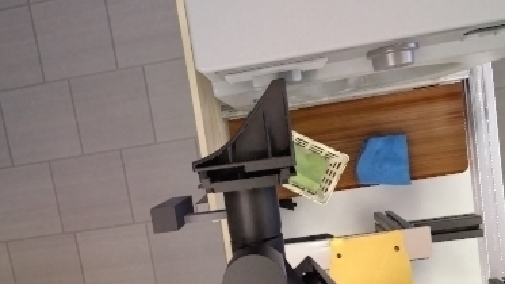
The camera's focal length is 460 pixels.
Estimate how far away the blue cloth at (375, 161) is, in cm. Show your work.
True size ≈ 9.4 cm
Edge pixels: (356, 164), (407, 158)
Apparent size = √((407 - 356)² + (164 - 158)²) = 51 px
Distance = focal length × true size / apparent size = 460 × 9.4 / 51 = 84.8 cm
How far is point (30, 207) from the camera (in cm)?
192.0
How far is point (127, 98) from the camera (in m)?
1.813
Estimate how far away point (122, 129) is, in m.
1.833
